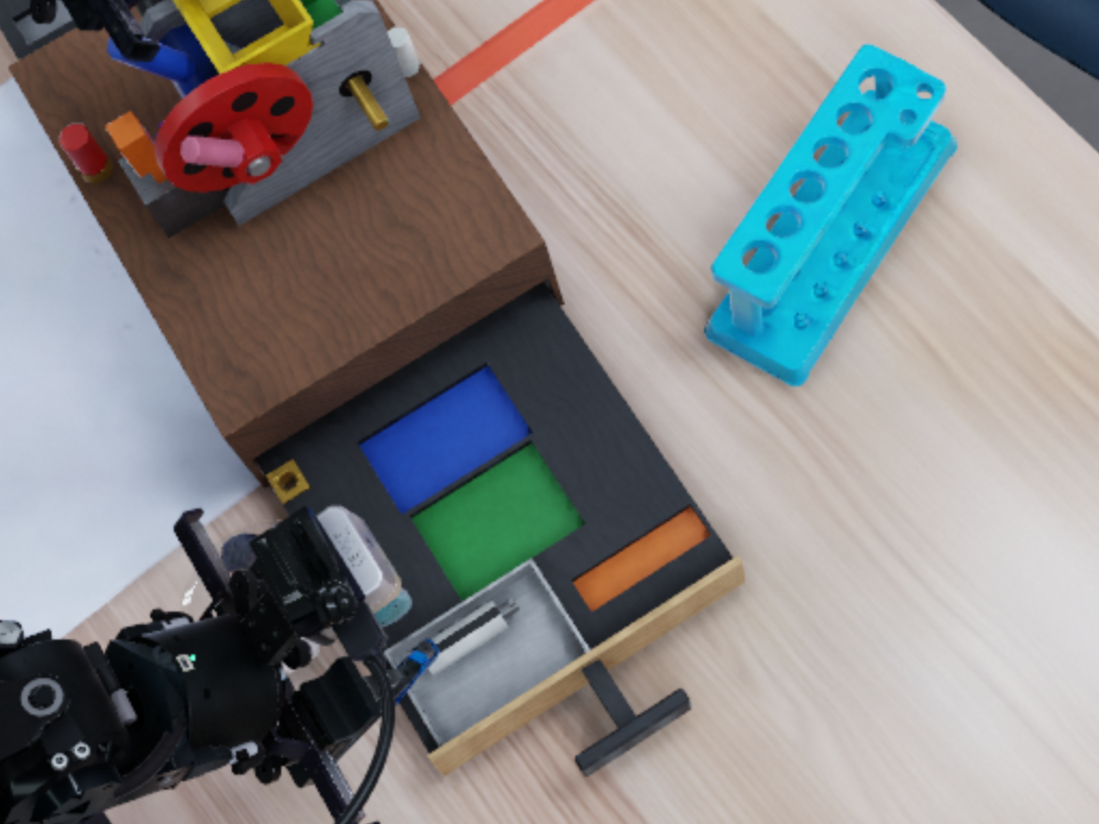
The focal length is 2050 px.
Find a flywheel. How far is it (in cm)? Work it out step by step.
Pixel: (232, 106)
Opposite edges: (161, 167), (310, 92)
Apparent size = sqrt((310 - 161)**2 + (167 - 92)**2) = 167 px
Real size ~ 7.7 cm
Distance from the camera = focal length * real size / apparent size = 2050 * 7.7 / 167 = 94.5 cm
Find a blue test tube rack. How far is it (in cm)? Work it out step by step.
Pixel: (823, 226)
Opposite edges: (737, 355), (923, 71)
Apparent size = sqrt((923 - 737)**2 + (355 - 71)**2) = 339 px
Real size ~ 17.1 cm
Distance from the camera = focal length * real size / apparent size = 2050 * 17.1 / 339 = 103.4 cm
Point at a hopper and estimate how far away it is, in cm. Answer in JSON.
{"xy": [288, 37], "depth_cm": 92.1}
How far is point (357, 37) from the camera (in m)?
0.948
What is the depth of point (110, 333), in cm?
109.2
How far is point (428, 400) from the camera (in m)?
1.040
